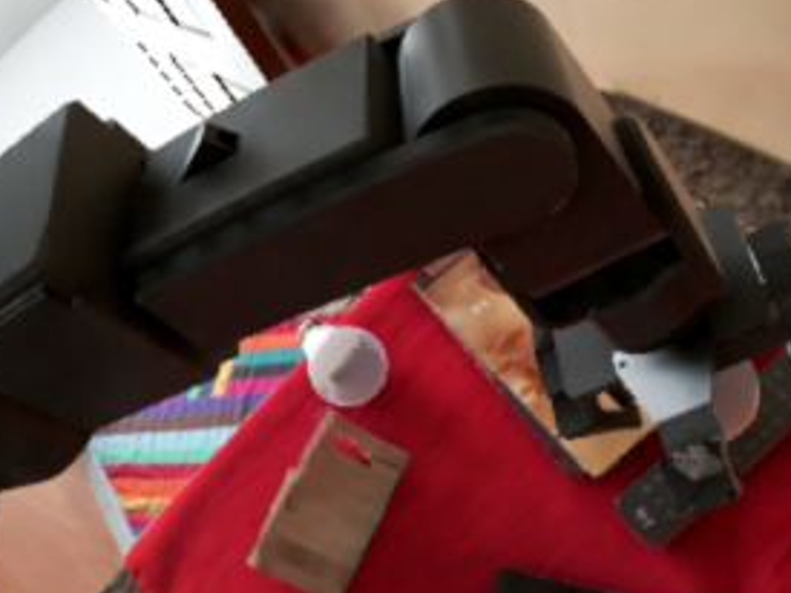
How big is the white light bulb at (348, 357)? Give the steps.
True span: about 5.7 cm
Edges: (307, 371), (382, 346)
Span in pixels = sqrt((382 - 307)^2 + (371 - 346)^2) = 79 px
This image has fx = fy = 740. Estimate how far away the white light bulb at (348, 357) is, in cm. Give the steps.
Distance = focal length * true span / span in pixels = 740 * 5.7 / 79 = 53.4 cm
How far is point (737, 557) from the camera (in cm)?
41.4
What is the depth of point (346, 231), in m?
0.215
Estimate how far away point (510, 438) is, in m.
0.498
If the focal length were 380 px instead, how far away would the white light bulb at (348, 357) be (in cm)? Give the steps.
Distance = focal length * true span / span in pixels = 380 * 5.7 / 79 = 27.4 cm
